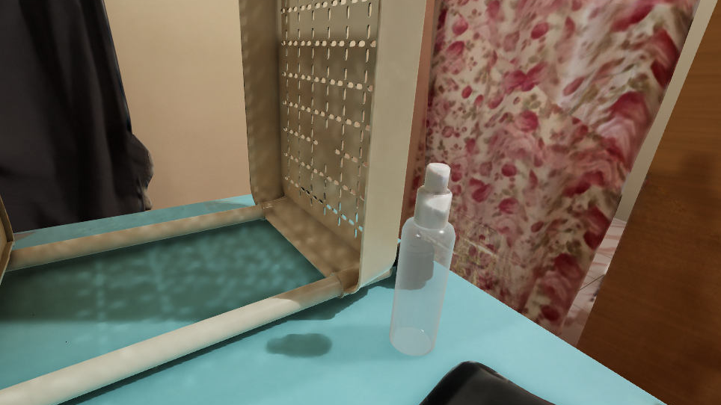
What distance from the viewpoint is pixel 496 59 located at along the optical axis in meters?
1.053

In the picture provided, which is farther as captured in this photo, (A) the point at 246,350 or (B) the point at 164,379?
(A) the point at 246,350

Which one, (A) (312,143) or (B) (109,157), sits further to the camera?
(B) (109,157)

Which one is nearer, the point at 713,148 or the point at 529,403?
the point at 529,403

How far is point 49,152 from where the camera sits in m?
0.656

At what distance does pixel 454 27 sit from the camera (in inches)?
44.63

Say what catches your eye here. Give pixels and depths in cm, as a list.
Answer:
- clear spray bottle (427,282): 23.6 cm

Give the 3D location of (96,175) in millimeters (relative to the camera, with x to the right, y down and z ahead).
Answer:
(-510, -51, 665)

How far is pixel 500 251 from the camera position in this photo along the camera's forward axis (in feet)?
3.896

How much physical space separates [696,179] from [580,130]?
252 mm

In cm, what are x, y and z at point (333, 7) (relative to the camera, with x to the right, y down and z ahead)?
(-2.5, -17.7, 31.5)

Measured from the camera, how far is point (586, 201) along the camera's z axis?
0.862 metres

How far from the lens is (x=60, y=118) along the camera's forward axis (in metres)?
0.649

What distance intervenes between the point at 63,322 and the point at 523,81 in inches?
43.14

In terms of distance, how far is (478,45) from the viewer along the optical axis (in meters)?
1.091

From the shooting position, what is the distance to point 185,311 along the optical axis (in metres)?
0.293

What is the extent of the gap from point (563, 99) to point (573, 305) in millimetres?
996

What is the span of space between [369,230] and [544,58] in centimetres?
93.4
